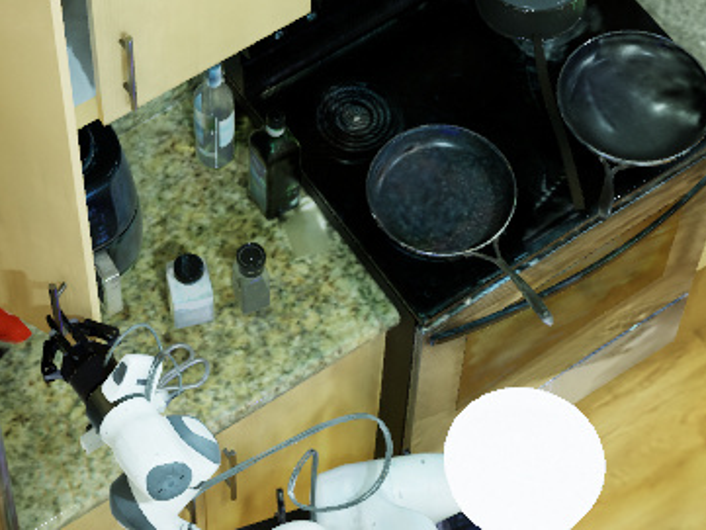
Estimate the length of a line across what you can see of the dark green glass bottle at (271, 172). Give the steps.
True size ≈ 9.8 cm
Opposite edges: (248, 172), (300, 172)
Size in the image = 300 - 248 = 52 px
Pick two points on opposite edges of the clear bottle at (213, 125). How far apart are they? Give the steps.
True size ≈ 7.4 cm
Opposite edges: (194, 125), (234, 125)
Size in the image = 234 - 194 = 40 px
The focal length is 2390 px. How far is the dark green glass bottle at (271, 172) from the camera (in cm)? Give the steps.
Distance from the camera = focal length * true size / size in the image = 2390 * 9.8 / 52 = 450.4 cm
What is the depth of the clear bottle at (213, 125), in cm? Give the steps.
Distance from the camera = focal length * true size / size in the image = 2390 * 7.4 / 40 = 442.1 cm
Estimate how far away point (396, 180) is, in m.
4.438
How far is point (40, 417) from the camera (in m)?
4.249
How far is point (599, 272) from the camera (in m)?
4.647
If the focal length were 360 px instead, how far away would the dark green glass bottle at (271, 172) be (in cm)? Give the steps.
Distance from the camera = focal length * true size / size in the image = 360 * 9.8 / 52 = 67.8 cm
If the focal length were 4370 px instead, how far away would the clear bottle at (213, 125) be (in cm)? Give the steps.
Distance from the camera = focal length * true size / size in the image = 4370 * 7.4 / 40 = 808.5 cm
